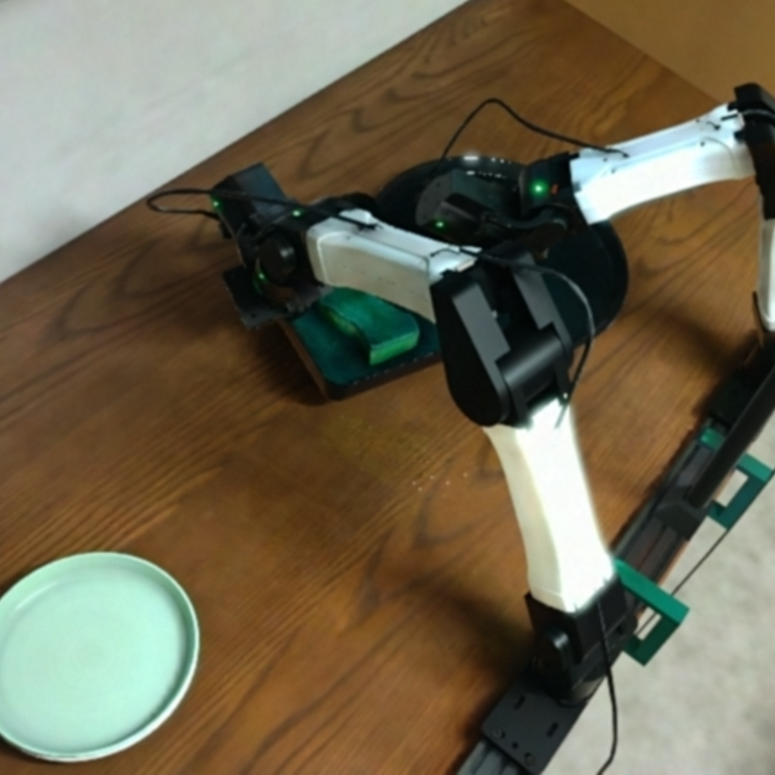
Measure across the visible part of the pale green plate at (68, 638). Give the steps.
Real span ≈ 18.1 cm
Opposite edges: (84, 554), (84, 755)
Span in the image = 755 − 554 = 201 px
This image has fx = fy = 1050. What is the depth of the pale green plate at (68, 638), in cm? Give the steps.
Distance from the camera = focal length × real span / span in the image = 1050 × 18.1 / 201 = 94.6 cm
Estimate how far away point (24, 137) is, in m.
1.100
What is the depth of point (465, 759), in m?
0.995
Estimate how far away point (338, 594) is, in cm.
106.7
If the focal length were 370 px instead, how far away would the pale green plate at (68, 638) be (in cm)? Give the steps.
Distance from the camera = focal length × real span / span in the image = 370 × 18.1 / 201 = 33.3 cm
